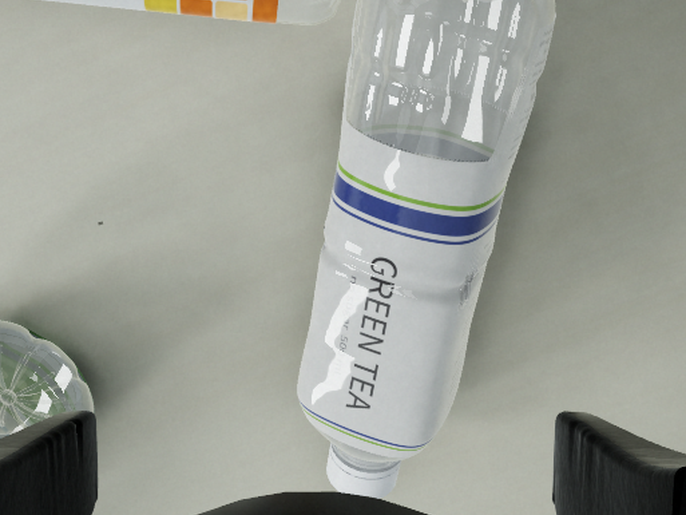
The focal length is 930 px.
Is the clear bottle near 452,16 right of the gripper or left of it? Reply in plain English. Hmm, right.
Where do I need to move, side to side and up and down, to be pointing at point 322,488? Reply in plain English. About 5 millimeters left and 112 millimeters down.
How far away from the viewer does the clear bottle near 452,16 sit? Reply in plain English. Around 264 millimeters.
How much more must the gripper move forward for its fingers to be level with point 322,488? Reply in plain English. Around 220 millimeters to go.
Quick one: in the hand's frame, is the clear bottle near 452,16 up or down from the tool line, and how far? Reply in plain English. You need 100 millimeters up.
